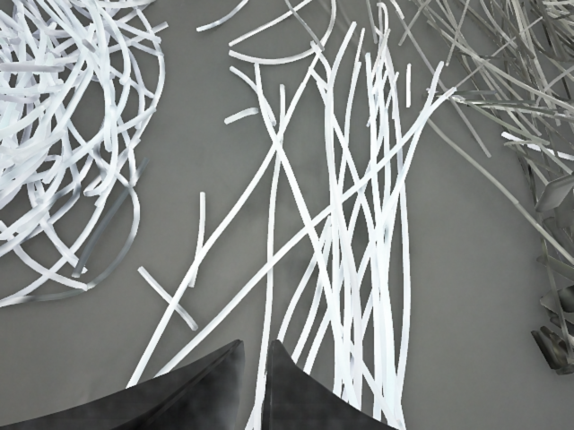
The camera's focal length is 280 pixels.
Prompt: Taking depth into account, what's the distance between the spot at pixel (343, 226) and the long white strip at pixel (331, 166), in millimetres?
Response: 41

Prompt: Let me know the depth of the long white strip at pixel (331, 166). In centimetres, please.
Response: 18.4

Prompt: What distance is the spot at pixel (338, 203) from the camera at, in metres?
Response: 0.176

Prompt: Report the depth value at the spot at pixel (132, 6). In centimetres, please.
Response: 27.4

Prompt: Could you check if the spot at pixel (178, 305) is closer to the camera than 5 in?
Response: no

